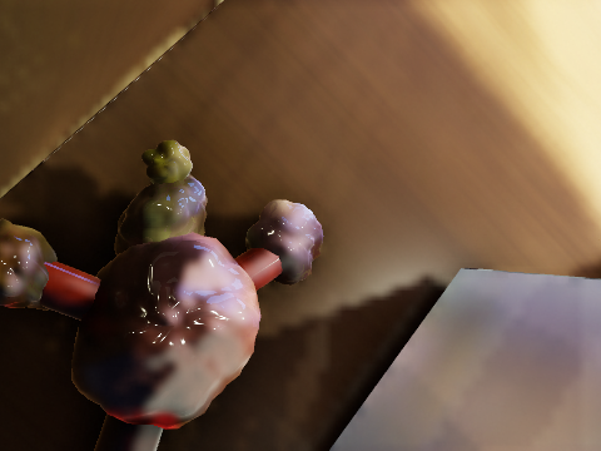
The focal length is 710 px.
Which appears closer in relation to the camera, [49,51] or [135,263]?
[49,51]

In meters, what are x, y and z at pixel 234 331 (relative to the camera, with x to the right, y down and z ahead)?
(-0.017, 0.027, 0.184)

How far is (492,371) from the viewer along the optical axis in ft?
0.67

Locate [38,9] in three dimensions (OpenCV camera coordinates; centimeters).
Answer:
(-4.2, -3.5, 11.6)

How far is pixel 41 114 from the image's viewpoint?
6.92 inches

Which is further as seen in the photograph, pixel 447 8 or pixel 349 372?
pixel 447 8

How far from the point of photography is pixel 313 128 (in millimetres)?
251

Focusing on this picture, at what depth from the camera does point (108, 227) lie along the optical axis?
0.22 metres

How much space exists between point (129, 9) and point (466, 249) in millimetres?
155

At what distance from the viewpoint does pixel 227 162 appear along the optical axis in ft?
0.78

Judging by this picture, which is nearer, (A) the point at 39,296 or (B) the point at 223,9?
(A) the point at 39,296

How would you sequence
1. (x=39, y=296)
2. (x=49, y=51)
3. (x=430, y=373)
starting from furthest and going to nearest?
(x=430, y=373), (x=39, y=296), (x=49, y=51)

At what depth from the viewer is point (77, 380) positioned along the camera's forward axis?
0.18 metres

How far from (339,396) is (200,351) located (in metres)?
0.07

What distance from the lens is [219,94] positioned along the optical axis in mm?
240

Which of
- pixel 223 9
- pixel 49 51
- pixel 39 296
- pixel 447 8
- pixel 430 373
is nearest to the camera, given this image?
pixel 49 51

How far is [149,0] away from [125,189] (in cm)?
7.0

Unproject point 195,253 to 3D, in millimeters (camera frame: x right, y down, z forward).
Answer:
(-28, 7, 190)

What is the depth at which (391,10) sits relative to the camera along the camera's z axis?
27.1 cm

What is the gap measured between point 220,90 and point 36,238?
8.5cm

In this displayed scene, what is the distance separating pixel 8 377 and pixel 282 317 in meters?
0.08

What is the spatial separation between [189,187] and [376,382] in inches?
3.72

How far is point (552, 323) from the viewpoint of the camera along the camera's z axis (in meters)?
0.20
